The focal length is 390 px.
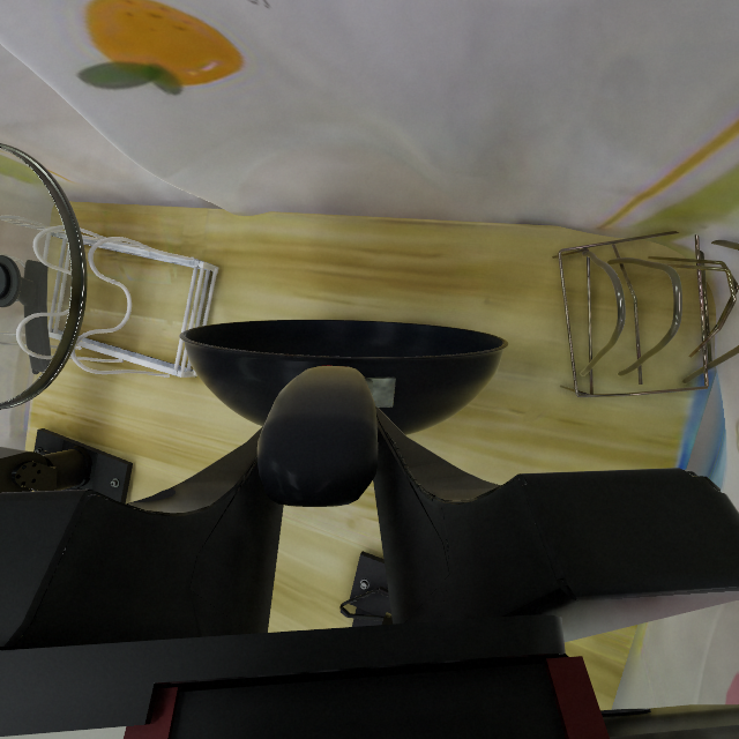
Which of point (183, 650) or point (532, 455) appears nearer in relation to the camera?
point (183, 650)

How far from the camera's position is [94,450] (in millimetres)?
670

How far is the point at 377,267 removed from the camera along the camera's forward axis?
1.795ft

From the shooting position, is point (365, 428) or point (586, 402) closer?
point (365, 428)

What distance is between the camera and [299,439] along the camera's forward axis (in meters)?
0.09

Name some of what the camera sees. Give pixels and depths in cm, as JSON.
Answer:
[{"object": "white wire dish rack", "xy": [140, 251], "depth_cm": 60.9}, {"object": "black frying pan", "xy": [322, 454], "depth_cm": 8.2}, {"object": "metal lid rack", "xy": [674, 283], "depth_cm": 32.1}]

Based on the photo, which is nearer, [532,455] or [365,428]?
[365,428]

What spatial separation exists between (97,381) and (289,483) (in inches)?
29.89

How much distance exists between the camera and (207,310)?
60.9 centimetres

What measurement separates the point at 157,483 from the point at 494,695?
0.74 m

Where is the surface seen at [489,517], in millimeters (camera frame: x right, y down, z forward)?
(13, 16, 43)

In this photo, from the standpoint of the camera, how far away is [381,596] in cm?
53.4

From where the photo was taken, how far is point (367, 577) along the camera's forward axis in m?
0.54

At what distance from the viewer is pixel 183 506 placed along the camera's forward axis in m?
0.06

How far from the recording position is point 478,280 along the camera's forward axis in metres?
0.51

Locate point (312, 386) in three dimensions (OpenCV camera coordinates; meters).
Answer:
(-0.017, 0.005, 0.114)

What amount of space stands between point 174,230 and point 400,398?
21.79 inches

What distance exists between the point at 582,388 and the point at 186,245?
0.61m
